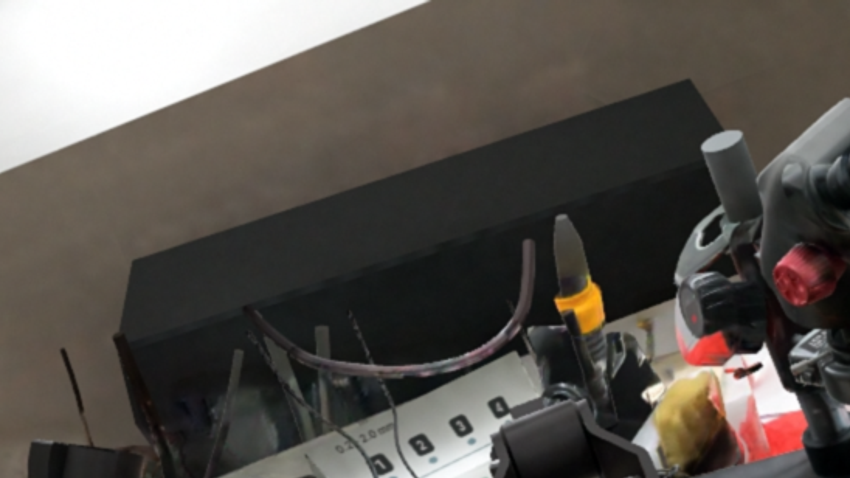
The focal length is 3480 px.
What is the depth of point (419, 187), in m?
2.974
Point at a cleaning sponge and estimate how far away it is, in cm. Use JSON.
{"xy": [700, 398], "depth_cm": 244.3}
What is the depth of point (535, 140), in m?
2.994
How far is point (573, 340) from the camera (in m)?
2.432
